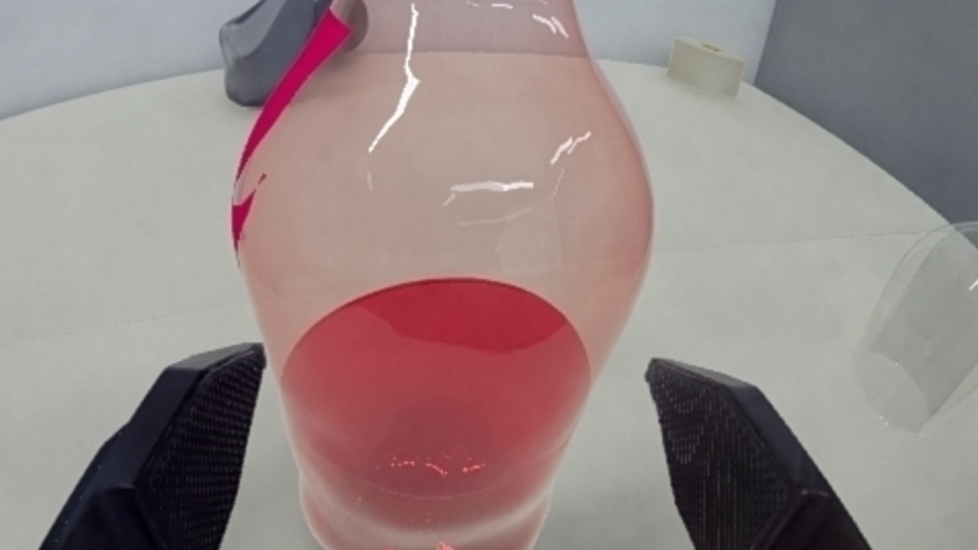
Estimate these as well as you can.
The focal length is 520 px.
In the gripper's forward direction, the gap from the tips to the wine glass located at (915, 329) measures 41 millimeters.
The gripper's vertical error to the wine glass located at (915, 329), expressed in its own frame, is 14 millimeters down.
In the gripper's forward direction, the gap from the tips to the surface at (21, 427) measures 16 millimeters.
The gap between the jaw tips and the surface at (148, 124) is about 386 millimeters.
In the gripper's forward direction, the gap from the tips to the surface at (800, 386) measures 61 millimeters.
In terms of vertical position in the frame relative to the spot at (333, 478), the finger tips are further up.
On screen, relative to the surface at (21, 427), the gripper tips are higher.
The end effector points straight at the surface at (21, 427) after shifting 159 millimeters left and 49 millimeters down.
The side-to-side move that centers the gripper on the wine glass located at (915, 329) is 188 millimeters right.
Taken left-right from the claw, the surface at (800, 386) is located 152 millimeters right.
